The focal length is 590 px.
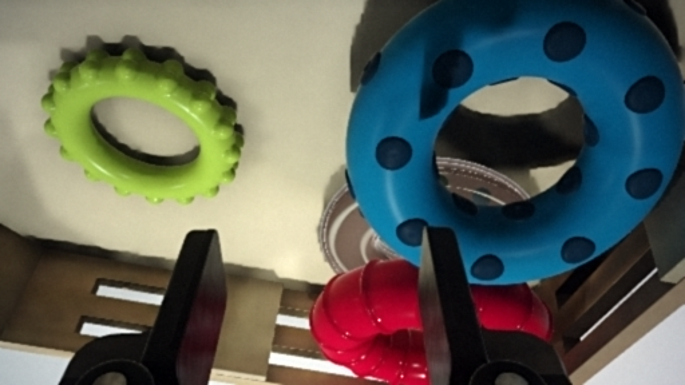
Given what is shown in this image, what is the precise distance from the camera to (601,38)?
5.53 inches

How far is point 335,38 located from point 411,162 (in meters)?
0.046

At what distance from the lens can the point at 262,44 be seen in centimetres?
18.0

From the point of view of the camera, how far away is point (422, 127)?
15.3 centimetres

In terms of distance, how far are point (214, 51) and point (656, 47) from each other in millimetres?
123

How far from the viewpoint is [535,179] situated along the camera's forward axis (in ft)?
0.701

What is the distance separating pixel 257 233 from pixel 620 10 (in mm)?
167

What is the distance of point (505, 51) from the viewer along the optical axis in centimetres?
14.2

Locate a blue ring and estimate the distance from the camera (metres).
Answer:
(530, 237), 0.175 metres

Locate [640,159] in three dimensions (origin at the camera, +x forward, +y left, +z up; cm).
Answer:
(15.8, -8.0, 0.9)

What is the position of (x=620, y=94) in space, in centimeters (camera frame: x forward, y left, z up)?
(14.8, -7.0, 2.5)

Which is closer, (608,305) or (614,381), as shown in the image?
(608,305)

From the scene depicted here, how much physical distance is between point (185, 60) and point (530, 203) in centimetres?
11.7

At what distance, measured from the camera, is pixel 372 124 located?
154 mm

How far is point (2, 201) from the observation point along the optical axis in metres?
0.257

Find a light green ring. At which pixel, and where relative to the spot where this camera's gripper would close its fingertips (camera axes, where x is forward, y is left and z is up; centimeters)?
(78, 146), offset (7.4, 8.8, 3.0)

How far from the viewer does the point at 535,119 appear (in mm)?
192

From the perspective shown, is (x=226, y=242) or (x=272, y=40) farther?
(x=226, y=242)
